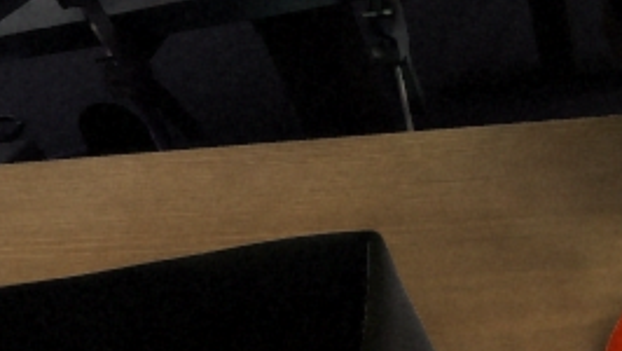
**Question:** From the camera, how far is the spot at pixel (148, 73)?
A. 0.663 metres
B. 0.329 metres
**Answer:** A.

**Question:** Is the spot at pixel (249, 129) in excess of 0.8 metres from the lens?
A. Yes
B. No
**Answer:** A.

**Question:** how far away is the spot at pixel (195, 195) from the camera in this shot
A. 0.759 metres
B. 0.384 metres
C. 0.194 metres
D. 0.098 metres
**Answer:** B.

